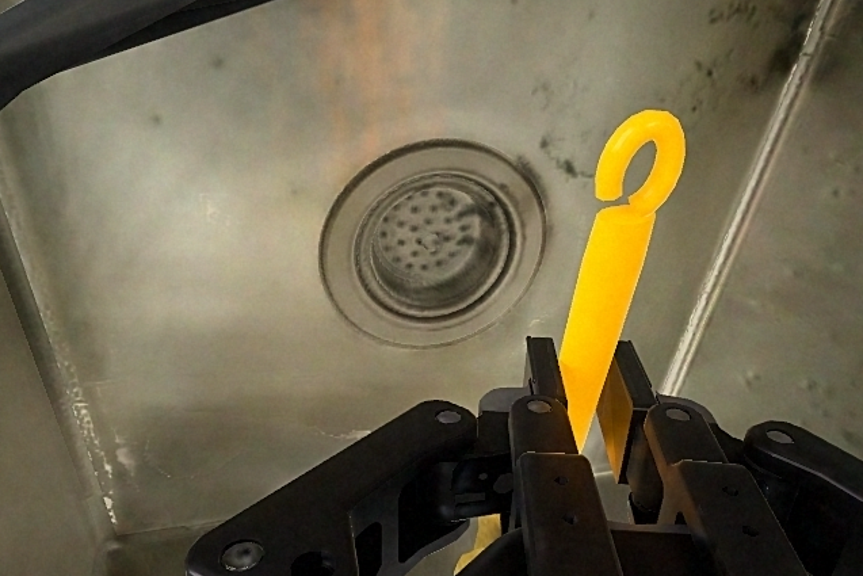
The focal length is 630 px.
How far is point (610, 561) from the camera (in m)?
0.083
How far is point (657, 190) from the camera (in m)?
0.123
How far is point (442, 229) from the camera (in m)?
0.327
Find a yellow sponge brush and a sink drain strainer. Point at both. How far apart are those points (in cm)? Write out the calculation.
Yellow sponge brush: at (577, 359), depth ≈ 15.1 cm
Sink drain strainer: at (446, 260), depth ≈ 34.0 cm
Gap across the image ≈ 6.8 cm
Depth gap = 34.0 - 15.1 = 18.9 cm
Straight-line distance = √(gap across the image² + depth gap²) = √(6.8² + 18.9²) = 20.1 cm
